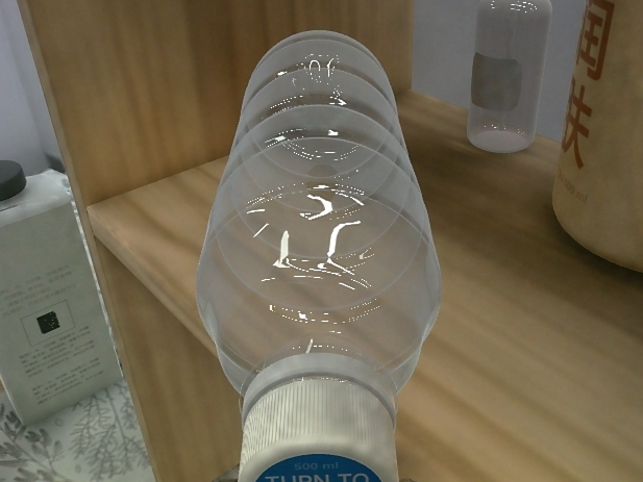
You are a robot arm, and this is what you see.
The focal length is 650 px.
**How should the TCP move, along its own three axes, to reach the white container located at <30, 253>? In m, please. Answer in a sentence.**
The gripper should go 0.182 m left, 0.113 m down and 0.250 m forward.

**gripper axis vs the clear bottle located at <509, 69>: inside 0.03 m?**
Nope

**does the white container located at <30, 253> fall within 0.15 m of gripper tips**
Nope

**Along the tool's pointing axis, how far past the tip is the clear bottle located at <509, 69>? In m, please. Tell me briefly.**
About 0.190 m, forward only.

